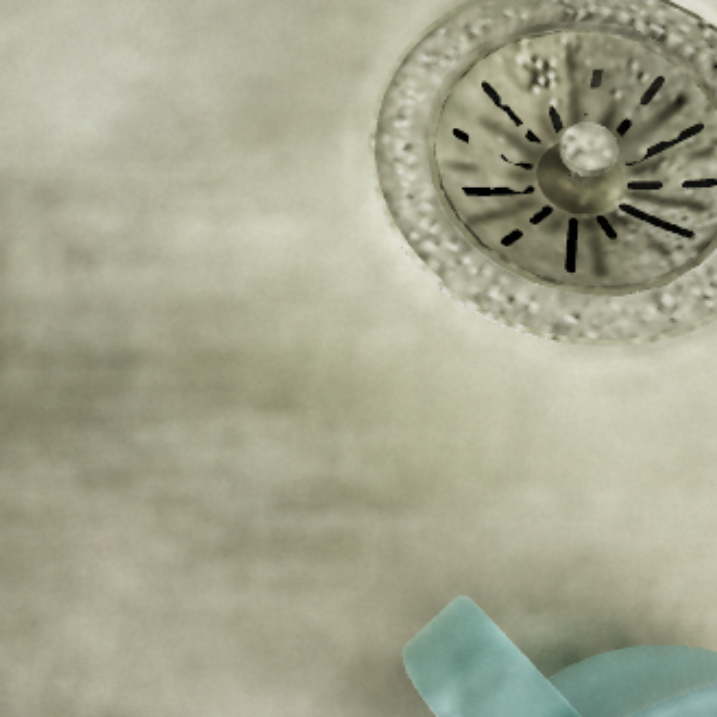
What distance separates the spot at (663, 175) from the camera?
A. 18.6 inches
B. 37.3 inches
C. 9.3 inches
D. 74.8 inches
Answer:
C
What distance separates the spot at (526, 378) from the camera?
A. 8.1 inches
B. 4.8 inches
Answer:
A
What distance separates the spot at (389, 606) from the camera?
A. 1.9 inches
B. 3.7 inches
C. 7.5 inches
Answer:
C
